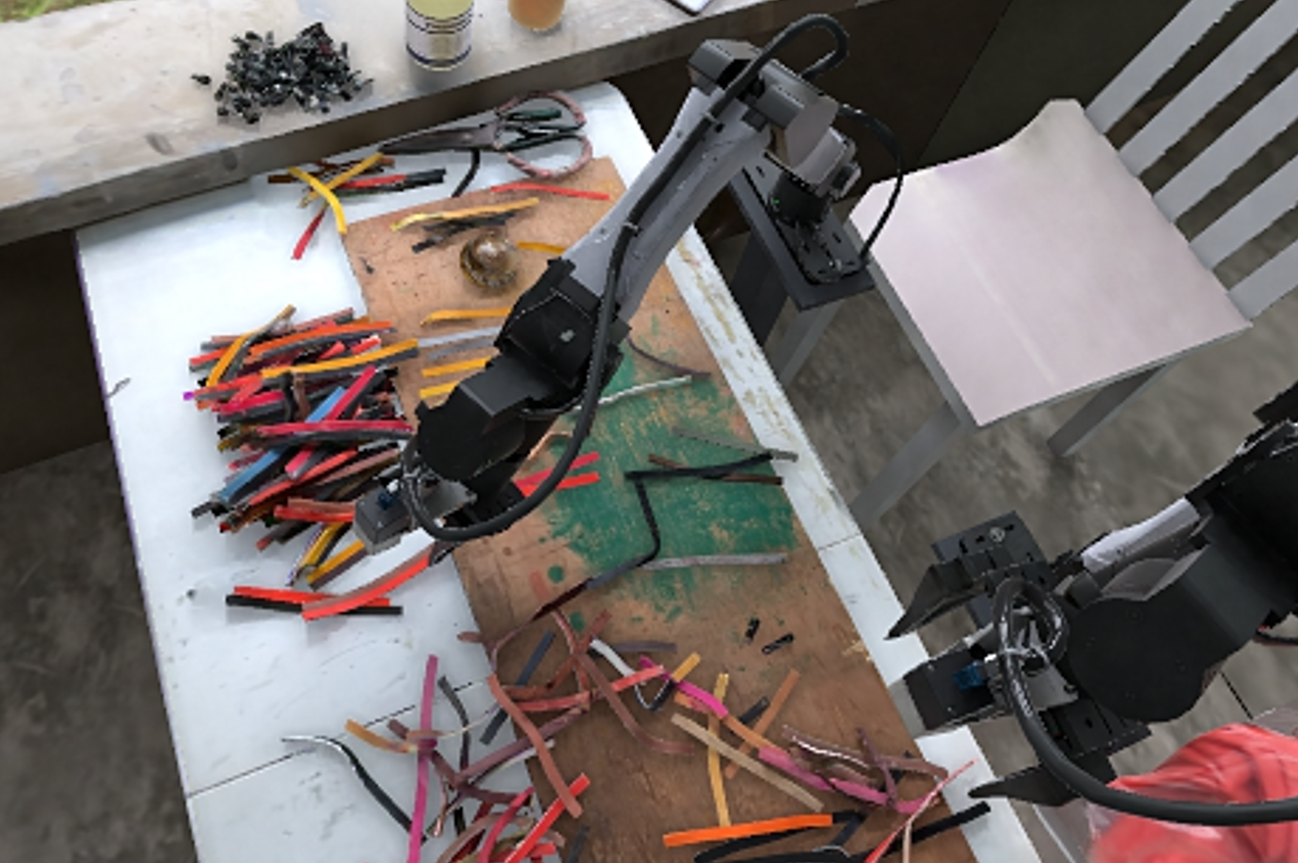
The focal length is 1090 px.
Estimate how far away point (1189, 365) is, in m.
1.968
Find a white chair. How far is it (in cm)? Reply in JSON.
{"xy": [1005, 297], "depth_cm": 140.3}
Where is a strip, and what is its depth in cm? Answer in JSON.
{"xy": [308, 568], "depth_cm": 95.0}
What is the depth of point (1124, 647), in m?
0.482
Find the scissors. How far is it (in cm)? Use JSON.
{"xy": [421, 139], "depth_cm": 121.5}
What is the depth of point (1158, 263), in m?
1.461
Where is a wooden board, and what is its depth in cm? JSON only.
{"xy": [847, 686], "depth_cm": 96.0}
